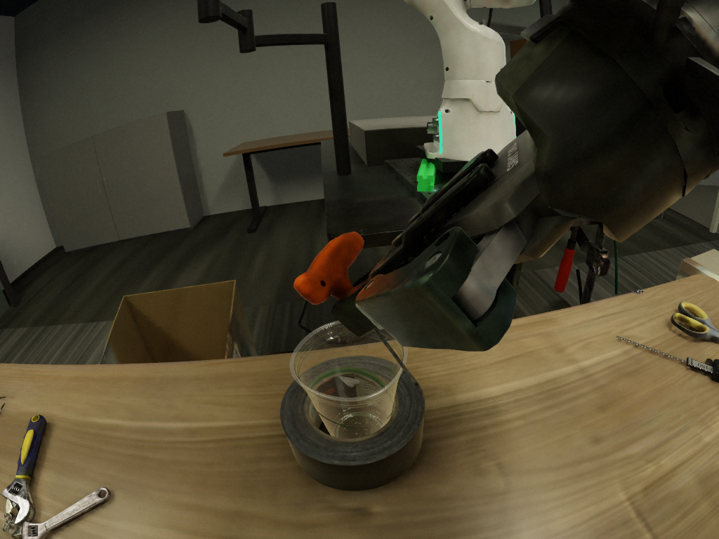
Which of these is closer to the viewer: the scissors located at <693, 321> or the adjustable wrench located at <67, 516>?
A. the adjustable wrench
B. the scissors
A.
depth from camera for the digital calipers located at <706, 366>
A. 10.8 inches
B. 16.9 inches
A.
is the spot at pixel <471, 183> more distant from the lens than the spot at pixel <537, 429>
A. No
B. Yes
A.
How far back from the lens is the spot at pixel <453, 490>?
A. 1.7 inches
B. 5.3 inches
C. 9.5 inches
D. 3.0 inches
C.
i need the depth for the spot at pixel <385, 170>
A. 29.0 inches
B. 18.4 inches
A.
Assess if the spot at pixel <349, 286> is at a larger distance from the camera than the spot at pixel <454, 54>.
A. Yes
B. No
B.
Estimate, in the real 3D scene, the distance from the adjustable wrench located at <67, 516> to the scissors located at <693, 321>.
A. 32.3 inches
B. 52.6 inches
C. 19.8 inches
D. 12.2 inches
A.
